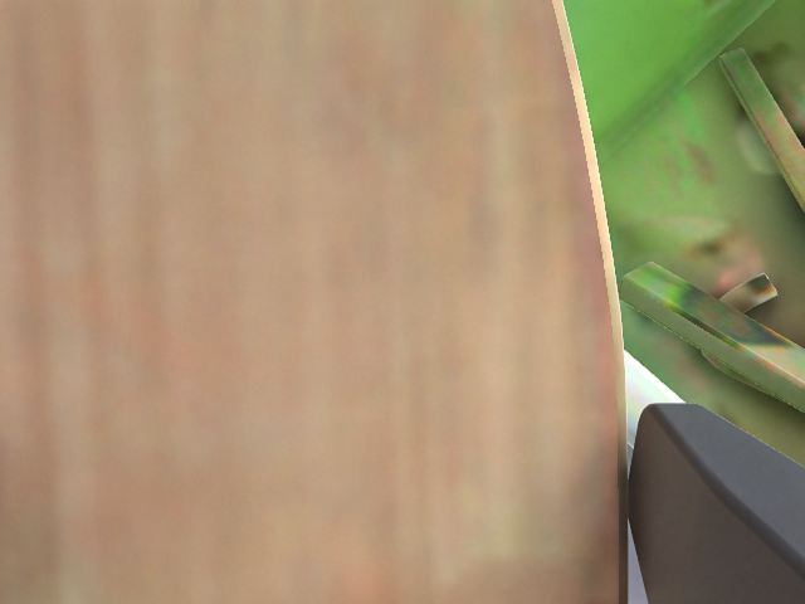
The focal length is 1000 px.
Question: For this image, determine the depth of the long narrow strip @ (741, 77).
Answer: 0.310m

Question: How far am I from the short flat mottled strip @ (711, 325), measured at the fingertips?
Answer: 0.208m

Question: If the gripper were to line up with the long narrow strip @ (741, 77), would it shift left or right?
Answer: Right

